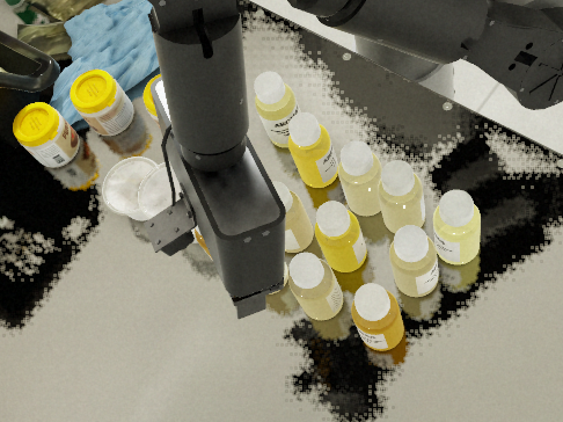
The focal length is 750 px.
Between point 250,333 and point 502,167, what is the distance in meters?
0.307

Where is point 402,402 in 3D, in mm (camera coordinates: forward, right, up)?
(697, 113, -178)

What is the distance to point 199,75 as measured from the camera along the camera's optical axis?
0.402 meters

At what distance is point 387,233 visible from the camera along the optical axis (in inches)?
30.39

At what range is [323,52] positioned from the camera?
88.5 centimetres

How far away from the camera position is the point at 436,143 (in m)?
0.803

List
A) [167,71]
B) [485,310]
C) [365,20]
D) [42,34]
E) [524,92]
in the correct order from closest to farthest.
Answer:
1. [167,71]
2. [365,20]
3. [524,92]
4. [485,310]
5. [42,34]

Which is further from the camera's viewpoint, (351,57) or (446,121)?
(351,57)

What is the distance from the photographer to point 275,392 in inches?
28.63

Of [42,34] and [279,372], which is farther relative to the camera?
[42,34]

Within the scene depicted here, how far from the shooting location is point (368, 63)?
2.837ft

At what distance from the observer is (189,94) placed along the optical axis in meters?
0.415

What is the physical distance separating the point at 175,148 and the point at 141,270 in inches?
13.80

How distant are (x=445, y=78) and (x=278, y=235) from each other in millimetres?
987

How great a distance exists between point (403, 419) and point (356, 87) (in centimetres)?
37.0

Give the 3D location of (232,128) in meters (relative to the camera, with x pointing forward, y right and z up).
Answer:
(0.445, -0.029, 0.049)

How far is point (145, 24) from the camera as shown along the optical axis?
92.7 centimetres
